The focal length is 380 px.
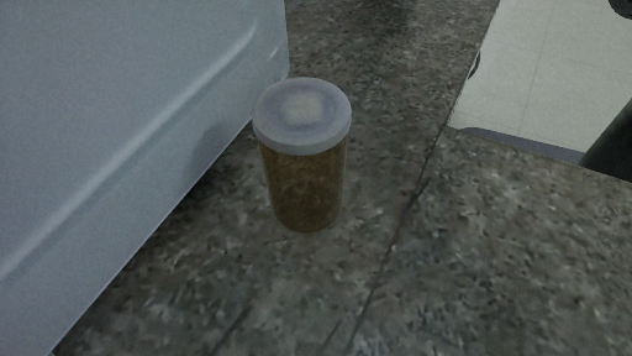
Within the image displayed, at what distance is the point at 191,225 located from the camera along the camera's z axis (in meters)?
0.351

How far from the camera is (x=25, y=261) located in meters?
0.211

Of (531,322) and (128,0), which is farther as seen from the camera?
(531,322)

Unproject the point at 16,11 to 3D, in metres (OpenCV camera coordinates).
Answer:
(-0.128, -0.071, 0.164)

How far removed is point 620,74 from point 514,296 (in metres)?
2.048

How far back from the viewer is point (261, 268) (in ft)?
1.063

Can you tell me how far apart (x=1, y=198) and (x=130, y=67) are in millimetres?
96

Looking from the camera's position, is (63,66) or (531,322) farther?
(531,322)

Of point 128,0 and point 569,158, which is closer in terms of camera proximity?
point 128,0

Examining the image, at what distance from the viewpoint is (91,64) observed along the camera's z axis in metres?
0.205

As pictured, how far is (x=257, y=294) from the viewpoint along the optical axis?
311 millimetres

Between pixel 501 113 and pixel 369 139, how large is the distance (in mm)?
1479

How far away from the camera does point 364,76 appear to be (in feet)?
1.555

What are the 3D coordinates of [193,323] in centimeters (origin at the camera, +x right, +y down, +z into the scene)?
(-9.6, 11.3, 29.8)

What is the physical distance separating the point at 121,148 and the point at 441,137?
0.308m

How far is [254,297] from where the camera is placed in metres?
0.309

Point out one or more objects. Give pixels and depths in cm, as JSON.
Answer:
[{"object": "jar", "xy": [310, 198], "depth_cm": 29.2}]

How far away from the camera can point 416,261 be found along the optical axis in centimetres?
32.5
